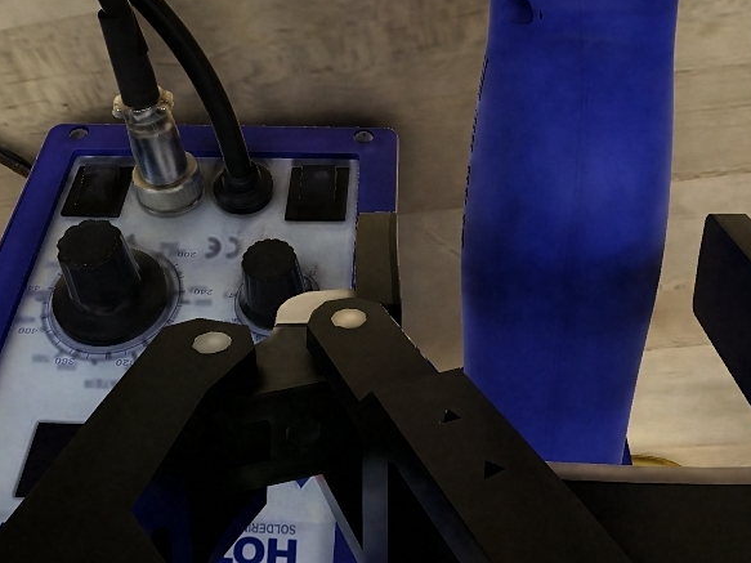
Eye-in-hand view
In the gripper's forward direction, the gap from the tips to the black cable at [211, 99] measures 5.0 cm.
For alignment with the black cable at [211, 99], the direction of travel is left.
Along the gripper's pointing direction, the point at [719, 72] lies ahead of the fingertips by 7.2 cm.
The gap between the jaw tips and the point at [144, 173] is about 10.3 cm.
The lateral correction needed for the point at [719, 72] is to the right.
